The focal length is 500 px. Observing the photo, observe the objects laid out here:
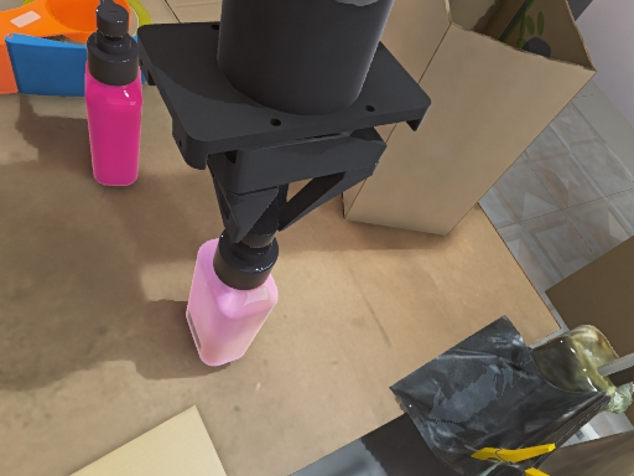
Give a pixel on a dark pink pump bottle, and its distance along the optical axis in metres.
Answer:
(103, 107), 0.366 metres

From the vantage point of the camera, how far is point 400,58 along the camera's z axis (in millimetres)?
413

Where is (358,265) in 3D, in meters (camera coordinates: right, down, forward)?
(0.041, 0.027, 0.488)

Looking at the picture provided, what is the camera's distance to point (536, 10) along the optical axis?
44.0 cm

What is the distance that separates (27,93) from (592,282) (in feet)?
5.57

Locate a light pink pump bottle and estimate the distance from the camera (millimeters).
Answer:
[211, 301], 304 millimeters

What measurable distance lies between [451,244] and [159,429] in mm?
344

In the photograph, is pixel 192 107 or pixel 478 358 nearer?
pixel 192 107

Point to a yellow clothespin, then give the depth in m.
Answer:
(516,454), 0.381 m

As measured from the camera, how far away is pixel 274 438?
38.0 centimetres

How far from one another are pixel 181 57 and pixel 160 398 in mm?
273

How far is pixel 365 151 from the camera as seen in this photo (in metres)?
0.20

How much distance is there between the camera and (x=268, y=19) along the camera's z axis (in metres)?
0.15

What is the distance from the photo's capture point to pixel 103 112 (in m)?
0.37

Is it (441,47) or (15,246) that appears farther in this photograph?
(15,246)

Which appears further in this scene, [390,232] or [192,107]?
[390,232]

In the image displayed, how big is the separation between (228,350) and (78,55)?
30.2 cm

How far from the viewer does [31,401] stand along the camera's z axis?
0.34 meters

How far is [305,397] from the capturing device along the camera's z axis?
40.4 centimetres

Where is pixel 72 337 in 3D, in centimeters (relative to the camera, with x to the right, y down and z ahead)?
(-18.3, 7.5, 37.2)
